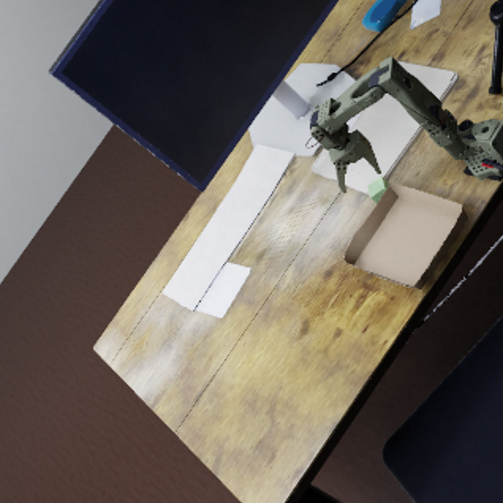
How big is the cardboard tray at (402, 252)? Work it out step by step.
Actual size ≈ 16.6 cm
Edge pixels: (380, 278), (430, 194)
Size in pixels = √((430 - 380)² + (278 - 194)²) = 98 px
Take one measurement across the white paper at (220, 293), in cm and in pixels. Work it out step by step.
Actual size ≈ 11.6 cm
Edge pixels: (208, 314), (238, 265)
Size in pixels = √((238 - 208)² + (314 - 265)²) = 57 px
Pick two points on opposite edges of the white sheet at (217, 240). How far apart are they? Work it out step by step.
Actual size ≈ 39.9 cm
Edge pixels: (178, 303), (277, 148)
Size in pixels = √((277 - 178)² + (303 - 148)²) = 184 px
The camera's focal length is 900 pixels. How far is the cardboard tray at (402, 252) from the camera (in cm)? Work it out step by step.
Depth = focal length × actual size / size in pixels = 900 × 16.6 / 98 = 152.4 cm
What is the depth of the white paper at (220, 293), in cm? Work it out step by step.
Depth = focal length × actual size / size in pixels = 900 × 11.6 / 57 = 183.2 cm
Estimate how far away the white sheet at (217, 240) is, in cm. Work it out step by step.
Depth = focal length × actual size / size in pixels = 900 × 39.9 / 184 = 195.2 cm
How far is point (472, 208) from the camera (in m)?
1.482
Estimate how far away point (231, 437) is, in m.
1.598
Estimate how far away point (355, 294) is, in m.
1.568
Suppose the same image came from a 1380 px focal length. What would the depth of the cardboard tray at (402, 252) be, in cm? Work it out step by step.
Depth = focal length × actual size / size in pixels = 1380 × 16.6 / 98 = 233.8 cm
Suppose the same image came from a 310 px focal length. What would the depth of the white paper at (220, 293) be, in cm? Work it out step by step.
Depth = focal length × actual size / size in pixels = 310 × 11.6 / 57 = 63.1 cm
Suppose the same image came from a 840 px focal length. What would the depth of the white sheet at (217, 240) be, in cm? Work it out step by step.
Depth = focal length × actual size / size in pixels = 840 × 39.9 / 184 = 182.2 cm
